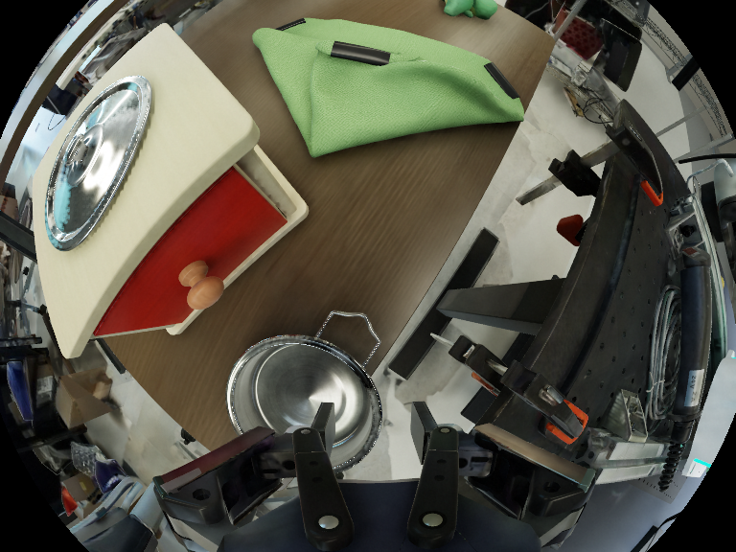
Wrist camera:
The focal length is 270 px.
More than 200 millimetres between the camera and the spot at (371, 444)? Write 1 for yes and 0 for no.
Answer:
0
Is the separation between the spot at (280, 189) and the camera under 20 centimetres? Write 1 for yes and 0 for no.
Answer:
1
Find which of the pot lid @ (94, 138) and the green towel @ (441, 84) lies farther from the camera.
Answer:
The green towel
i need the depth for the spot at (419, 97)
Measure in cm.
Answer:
Roughly 17.3 centimetres
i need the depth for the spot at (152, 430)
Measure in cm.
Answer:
Roughly 82.6 centimetres
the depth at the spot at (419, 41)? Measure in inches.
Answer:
Roughly 7.8 inches
